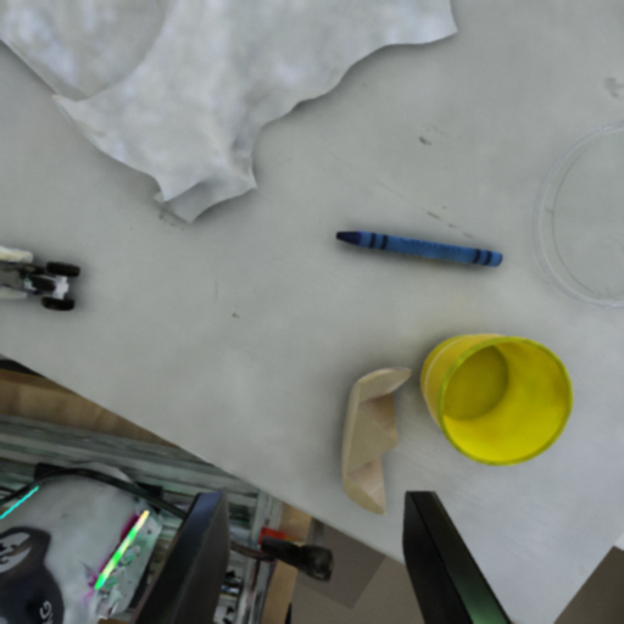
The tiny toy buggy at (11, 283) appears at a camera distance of 126 mm.
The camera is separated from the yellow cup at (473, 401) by 143 mm.
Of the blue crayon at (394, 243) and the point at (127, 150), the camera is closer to the point at (127, 150).
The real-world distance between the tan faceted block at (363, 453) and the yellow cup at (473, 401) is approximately 70 mm.
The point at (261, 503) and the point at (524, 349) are 385 mm apart.
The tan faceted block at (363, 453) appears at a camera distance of 124 mm.
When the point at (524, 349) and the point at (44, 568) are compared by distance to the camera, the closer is the point at (524, 349).
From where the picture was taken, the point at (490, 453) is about 118 mm away.
